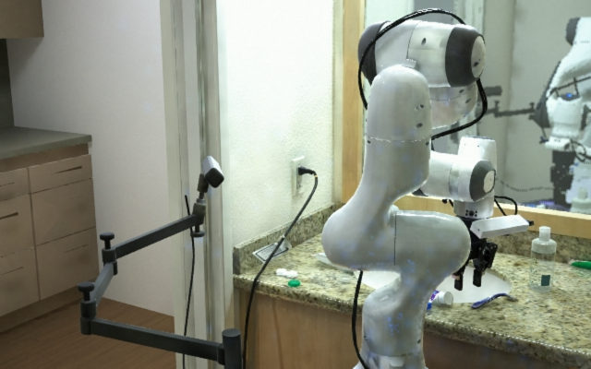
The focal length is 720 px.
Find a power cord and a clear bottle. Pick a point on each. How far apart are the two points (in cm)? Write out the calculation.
Power cord: at (310, 172), depth ≈ 213.1 cm
Clear bottle: at (539, 251), depth ≈ 178.3 cm
Gap in the image plane ≈ 59.2 cm
Depth gap = 213.1 − 178.3 = 34.8 cm
Distance = √(gap in the image plane² + depth gap²) = √(59.2² + 34.8²) = 68.7 cm
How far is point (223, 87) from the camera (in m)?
1.793
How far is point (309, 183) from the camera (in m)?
2.241
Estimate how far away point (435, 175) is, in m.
1.517
